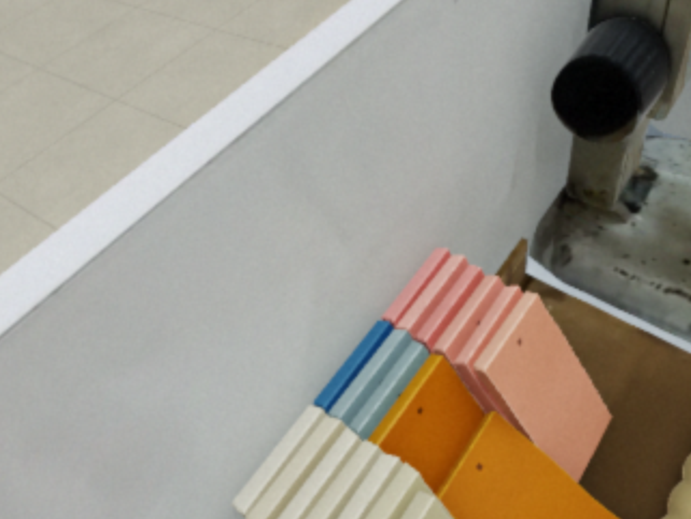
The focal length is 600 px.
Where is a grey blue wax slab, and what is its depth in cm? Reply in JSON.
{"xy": [403, 367], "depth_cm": 26.2}
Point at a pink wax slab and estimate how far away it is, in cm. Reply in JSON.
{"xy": [453, 298], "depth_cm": 28.2}
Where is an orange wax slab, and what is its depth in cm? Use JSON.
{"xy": [502, 483], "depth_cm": 26.4}
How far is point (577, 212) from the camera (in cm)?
43.0
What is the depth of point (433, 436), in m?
0.262
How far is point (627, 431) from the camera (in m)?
0.314
